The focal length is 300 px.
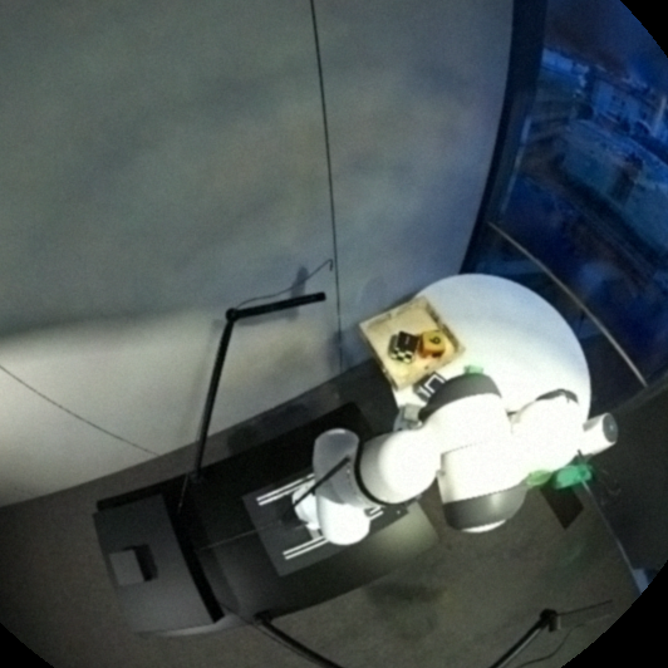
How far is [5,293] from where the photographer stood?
1.783ft

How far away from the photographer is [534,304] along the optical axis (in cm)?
117.5

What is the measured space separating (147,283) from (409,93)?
1.123m

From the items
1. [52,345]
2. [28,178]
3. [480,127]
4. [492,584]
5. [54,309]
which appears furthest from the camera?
[492,584]

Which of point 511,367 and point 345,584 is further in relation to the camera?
point 511,367

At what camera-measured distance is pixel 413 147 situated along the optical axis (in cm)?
99.0

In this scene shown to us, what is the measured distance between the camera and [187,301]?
40.31 inches

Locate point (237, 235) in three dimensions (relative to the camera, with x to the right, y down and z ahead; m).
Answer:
(-0.316, -0.325, 0.929)

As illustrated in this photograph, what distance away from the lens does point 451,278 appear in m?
1.275

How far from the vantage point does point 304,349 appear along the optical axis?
169.9 centimetres

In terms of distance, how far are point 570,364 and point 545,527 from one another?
1401mm

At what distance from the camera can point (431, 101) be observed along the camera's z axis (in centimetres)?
84.7

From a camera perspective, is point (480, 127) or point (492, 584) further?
point (492, 584)

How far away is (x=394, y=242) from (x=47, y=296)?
1.459 meters

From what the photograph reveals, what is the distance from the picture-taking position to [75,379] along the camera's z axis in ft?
3.179

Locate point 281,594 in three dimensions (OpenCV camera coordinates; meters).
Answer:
(-0.140, 0.837, 0.708)

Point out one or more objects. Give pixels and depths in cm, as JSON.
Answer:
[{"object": "toy cube", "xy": [399, 350], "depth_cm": 100.9}, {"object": "wooden tray", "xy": [384, 325], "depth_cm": 115.3}, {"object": "multicoloured cube", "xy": [433, 344], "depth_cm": 101.0}]

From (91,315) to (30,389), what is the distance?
592mm
